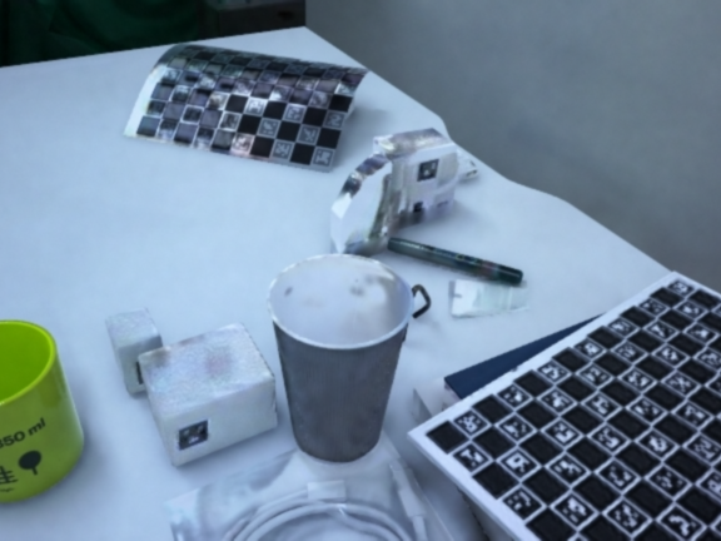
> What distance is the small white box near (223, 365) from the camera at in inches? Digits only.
19.5
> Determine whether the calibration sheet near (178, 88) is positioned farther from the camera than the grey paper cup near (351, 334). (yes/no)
Yes
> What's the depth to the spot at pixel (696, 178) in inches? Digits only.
42.5
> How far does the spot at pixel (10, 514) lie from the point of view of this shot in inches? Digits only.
17.8
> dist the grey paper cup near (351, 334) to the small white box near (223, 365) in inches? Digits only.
3.9
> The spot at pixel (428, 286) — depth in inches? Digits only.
26.5
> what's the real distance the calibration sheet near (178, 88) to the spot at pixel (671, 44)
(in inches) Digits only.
29.9
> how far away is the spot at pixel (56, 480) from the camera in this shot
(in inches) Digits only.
18.5
